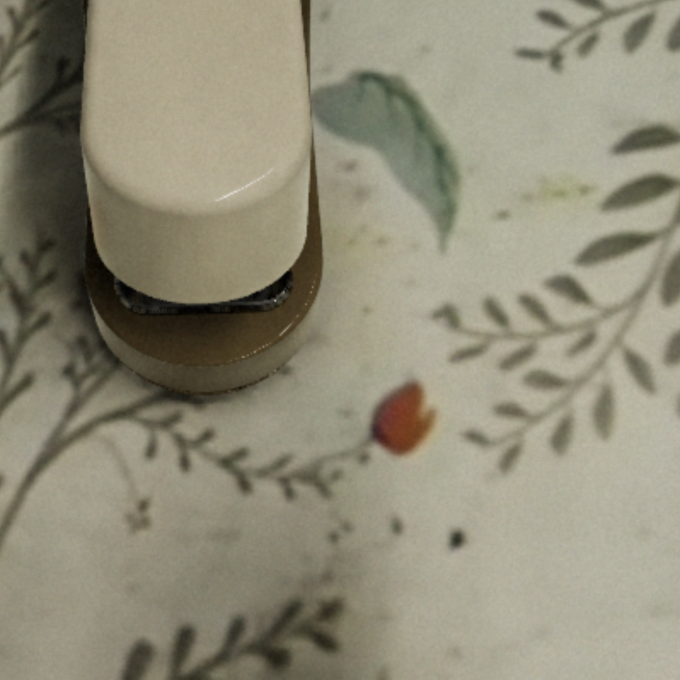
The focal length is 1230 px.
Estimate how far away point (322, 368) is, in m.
0.145
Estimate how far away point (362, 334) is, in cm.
14.7
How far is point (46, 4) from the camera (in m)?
0.170
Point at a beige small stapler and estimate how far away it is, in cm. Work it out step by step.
Position in the image: (172, 188)
Edge pixels: (80, 130), (311, 124)
Apparent size = √((311 - 80)² + (130 - 124)²) = 231 px
Real size ≈ 2.1 cm
Distance = focal length · real size / apparent size = 1230 · 2.1 / 231 = 11.2 cm
